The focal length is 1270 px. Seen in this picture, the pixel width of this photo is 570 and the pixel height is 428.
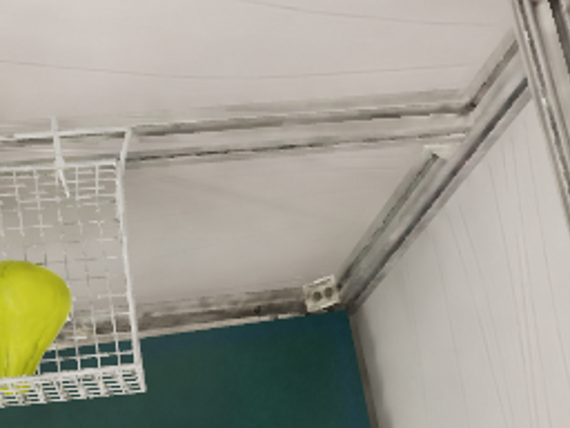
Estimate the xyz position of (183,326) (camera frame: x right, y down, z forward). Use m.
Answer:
(-0.101, 0.112, 1.256)

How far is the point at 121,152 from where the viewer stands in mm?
852

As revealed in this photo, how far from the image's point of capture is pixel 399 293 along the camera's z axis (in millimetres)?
1206

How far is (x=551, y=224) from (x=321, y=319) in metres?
0.428

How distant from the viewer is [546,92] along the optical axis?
75.4cm

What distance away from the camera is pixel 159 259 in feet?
3.821

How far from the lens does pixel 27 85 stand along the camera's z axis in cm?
80.7

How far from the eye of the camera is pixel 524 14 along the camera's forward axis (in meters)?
0.773

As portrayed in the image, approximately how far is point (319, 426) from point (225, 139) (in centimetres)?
44.7

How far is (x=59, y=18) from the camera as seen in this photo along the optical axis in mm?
739

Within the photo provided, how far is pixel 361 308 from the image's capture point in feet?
4.354

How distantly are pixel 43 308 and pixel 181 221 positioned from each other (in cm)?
27.6

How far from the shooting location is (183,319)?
50.97 inches

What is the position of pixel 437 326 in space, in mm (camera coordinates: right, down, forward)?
(134, 99, 1117)

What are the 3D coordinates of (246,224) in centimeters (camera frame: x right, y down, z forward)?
(-3.4, 0.9, 111.8)
